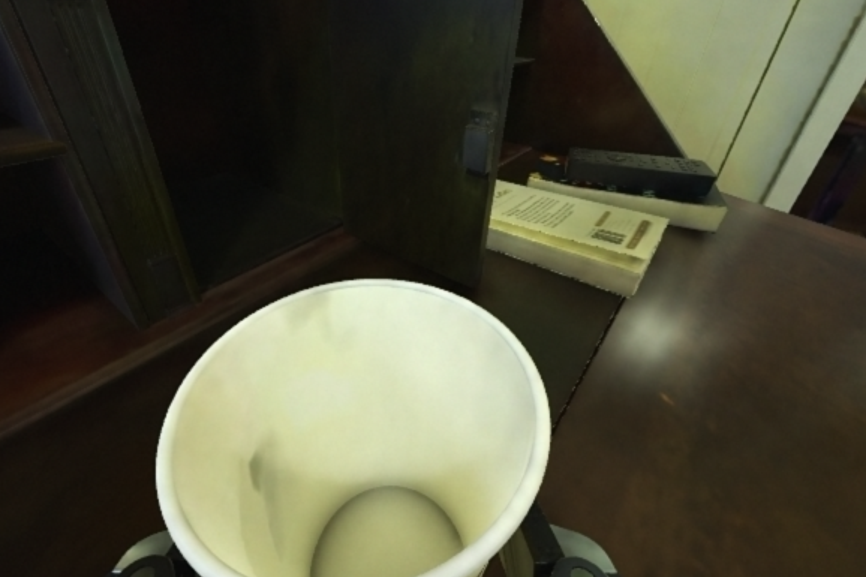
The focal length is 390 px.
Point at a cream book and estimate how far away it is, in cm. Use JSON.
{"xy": [535, 221], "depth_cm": 36.5}
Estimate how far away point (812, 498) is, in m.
0.194
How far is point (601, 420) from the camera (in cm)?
21.7
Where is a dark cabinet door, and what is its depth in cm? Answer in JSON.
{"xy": [429, 207], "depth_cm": 30.3}
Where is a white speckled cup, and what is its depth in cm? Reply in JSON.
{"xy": [298, 465], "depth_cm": 14.4}
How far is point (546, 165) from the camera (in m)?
0.491
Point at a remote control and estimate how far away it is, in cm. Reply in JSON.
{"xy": [579, 164], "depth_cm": 42.8}
